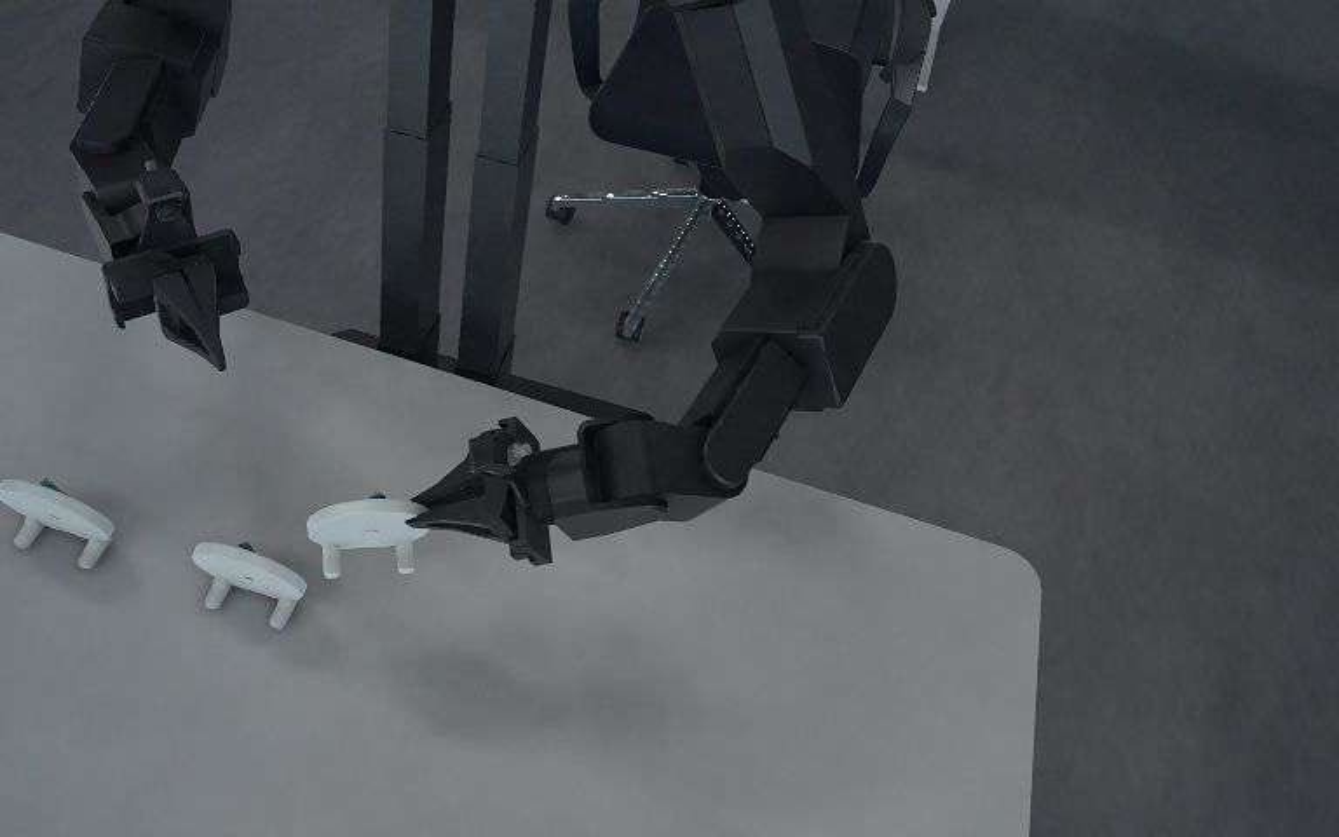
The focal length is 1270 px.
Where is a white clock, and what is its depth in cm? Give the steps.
Position in the image: (222, 558)
Opposite edges: (199, 566), (301, 596)
Span in the image = sqrt((301 - 199)**2 + (596 - 566)**2) = 106 px
True span ~ 8.9 cm
Depth = focal length * true span / span in the image = 1270 * 8.9 / 106 = 106.6 cm
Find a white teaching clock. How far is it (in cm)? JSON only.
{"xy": [386, 523], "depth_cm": 96.4}
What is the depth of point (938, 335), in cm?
260.4
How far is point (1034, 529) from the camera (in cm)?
229.6
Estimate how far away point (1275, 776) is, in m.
2.03
